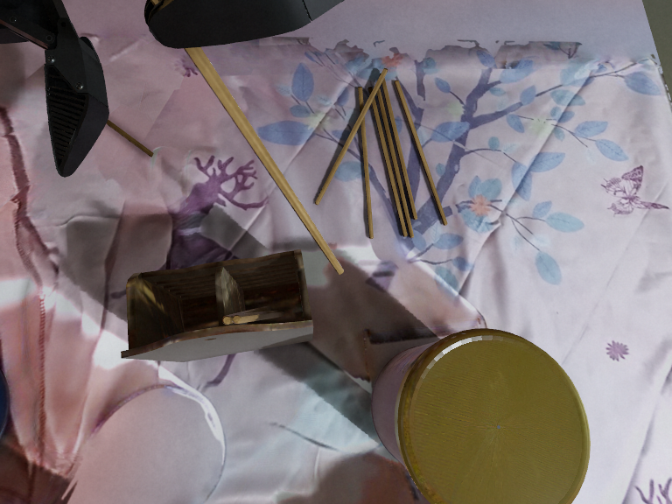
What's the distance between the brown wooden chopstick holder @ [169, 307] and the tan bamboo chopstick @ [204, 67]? About 29.1 cm.
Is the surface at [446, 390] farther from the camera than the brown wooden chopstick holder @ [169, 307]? No.
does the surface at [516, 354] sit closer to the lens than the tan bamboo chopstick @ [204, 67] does No.
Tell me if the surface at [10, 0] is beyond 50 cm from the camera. No.
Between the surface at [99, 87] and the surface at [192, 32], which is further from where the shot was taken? That's the surface at [99, 87].
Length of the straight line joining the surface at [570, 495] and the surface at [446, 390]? 10.0 cm or so.
